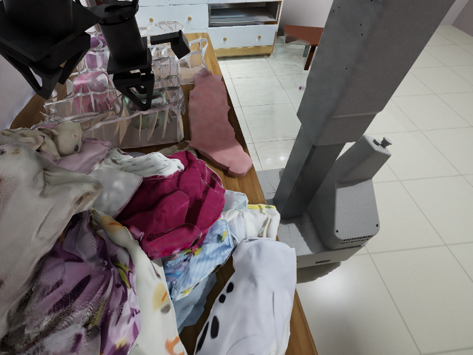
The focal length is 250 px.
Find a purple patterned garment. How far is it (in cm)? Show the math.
Position in the image: (86, 284)
Edges: (36, 279), (140, 316)
Span in pixels = sqrt((140 - 36)^2 + (316 - 279)^2) = 110 px
Physical span ≈ 9.0 cm
Distance from the camera = focal length * physical span / span in pixels = 250 * 9.0 / 110 = 20.5 cm
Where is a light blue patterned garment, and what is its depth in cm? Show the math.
Position in the image: (205, 249)
Edges: (167, 287), (229, 233)
Span in pixels = sqrt((229 - 167)^2 + (287 - 233)^2) = 82 px
Physical span ≈ 10.3 cm
Distance from the camera = focal length * physical span / span in pixels = 250 * 10.3 / 82 = 31.4 cm
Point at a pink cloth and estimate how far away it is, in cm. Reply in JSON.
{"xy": [211, 129], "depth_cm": 55.6}
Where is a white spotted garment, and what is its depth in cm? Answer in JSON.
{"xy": [246, 335], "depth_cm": 27.0}
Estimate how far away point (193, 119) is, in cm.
57.6
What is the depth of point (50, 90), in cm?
30.0
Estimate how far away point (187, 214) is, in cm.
34.4
